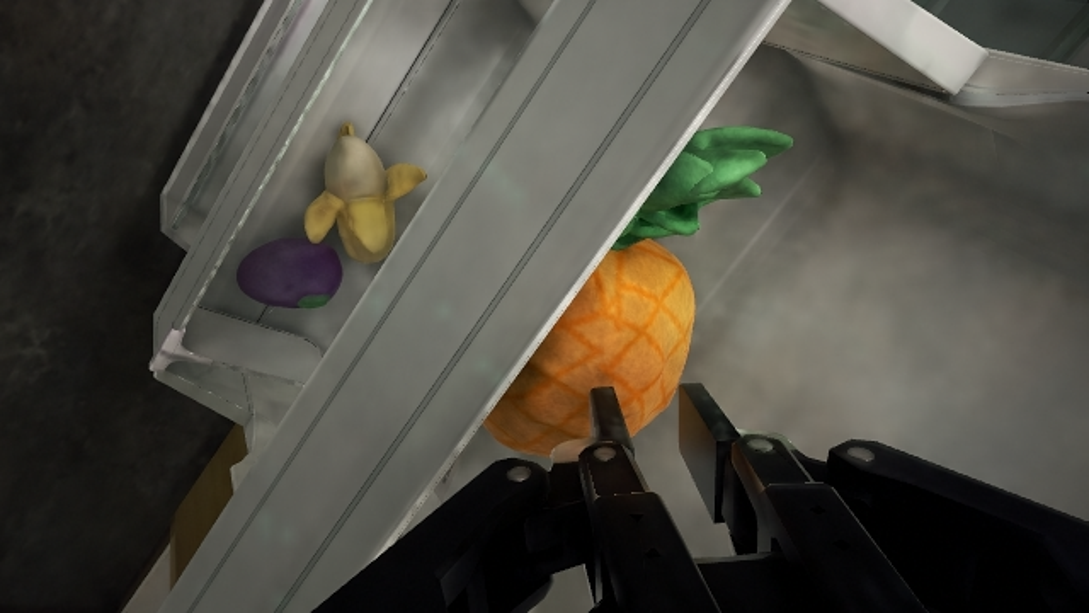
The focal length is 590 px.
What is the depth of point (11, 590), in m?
1.195
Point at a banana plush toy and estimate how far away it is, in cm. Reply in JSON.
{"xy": [354, 196], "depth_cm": 49.5}
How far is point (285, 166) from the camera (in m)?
0.503
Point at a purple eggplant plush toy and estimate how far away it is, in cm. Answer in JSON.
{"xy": [300, 268], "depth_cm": 49.7}
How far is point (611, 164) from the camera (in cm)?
16.0
